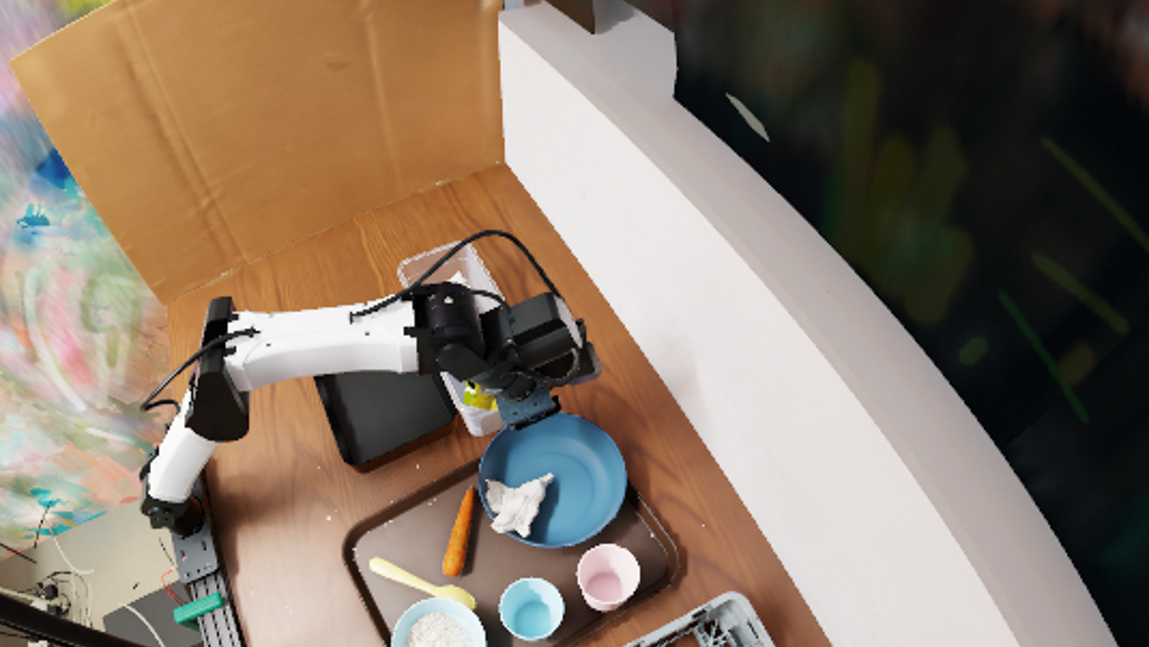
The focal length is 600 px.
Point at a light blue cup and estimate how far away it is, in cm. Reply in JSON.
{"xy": [522, 613], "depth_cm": 76.5}
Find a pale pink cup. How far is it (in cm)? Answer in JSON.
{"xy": [602, 579], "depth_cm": 79.0}
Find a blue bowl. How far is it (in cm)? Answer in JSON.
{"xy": [568, 446], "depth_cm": 88.8}
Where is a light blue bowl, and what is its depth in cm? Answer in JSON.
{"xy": [441, 605], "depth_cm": 74.1}
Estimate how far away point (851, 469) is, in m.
0.586
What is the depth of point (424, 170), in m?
1.151
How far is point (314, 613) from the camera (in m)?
0.760
